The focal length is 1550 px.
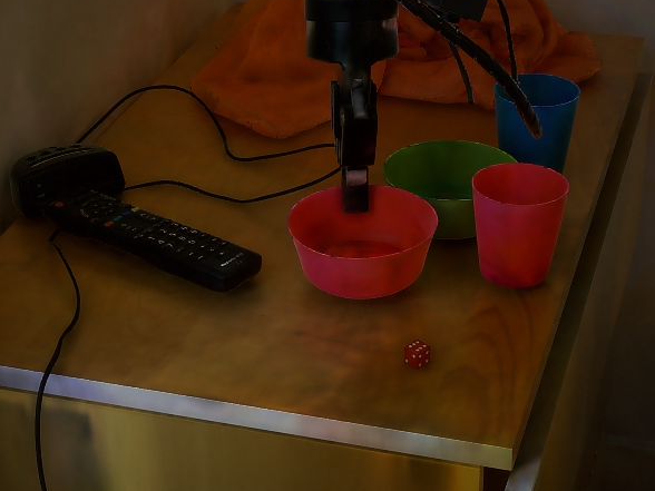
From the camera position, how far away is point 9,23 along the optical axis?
4.425ft

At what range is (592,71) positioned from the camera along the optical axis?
5.252ft

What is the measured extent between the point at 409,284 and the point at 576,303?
0.172 m

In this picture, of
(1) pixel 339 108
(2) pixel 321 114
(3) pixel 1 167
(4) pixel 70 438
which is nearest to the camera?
(4) pixel 70 438

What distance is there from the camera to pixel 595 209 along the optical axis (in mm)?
1455

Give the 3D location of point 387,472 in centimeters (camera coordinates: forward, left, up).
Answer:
(109.3, -4.2, -16.1)

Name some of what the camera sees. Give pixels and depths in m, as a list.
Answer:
- red die [419, 359]: 1.133 m
- red cup [516, 245]: 1.203 m
- black remote [93, 222]: 1.299 m
- red bowl [323, 244]: 1.275 m

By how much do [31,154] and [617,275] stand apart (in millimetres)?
618

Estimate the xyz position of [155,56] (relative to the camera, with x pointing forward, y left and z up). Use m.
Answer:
(1.692, 0.188, 0.207)

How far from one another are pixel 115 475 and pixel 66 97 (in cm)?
45.3

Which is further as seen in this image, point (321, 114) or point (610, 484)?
point (610, 484)

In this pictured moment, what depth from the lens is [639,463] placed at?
2.046 metres

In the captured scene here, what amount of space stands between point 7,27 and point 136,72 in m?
0.309

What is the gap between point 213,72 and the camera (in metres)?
1.576

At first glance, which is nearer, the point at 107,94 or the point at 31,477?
the point at 31,477

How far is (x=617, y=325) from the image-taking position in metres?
1.976

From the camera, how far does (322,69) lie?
1.548m

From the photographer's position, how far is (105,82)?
1568 millimetres
